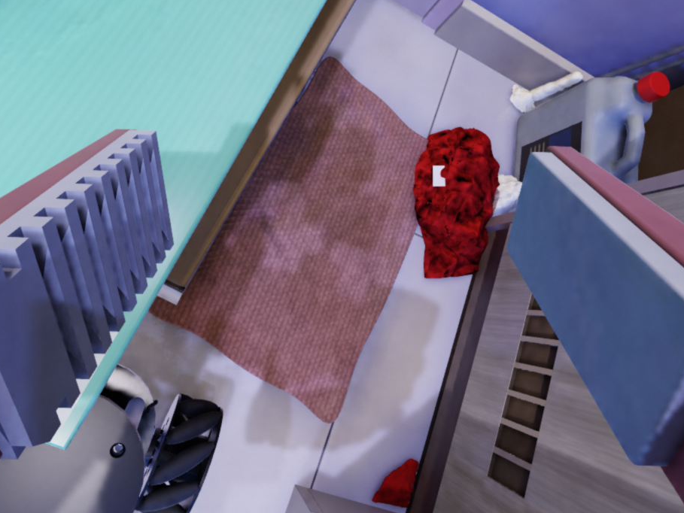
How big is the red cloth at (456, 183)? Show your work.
True span: about 29.8 cm
Edge pixels: (456, 127), (456, 276)
Span in pixels = 276 - 127 = 149 px
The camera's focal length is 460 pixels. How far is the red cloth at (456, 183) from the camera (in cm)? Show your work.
Distance = focal length * true span / span in pixels = 460 * 29.8 / 149 = 92.0 cm
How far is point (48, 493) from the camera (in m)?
0.391
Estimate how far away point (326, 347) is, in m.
0.792
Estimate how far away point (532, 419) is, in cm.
62.1
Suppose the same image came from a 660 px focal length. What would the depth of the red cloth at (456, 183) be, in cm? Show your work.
Distance = focal length * true span / span in pixels = 660 * 29.8 / 149 = 132.0 cm
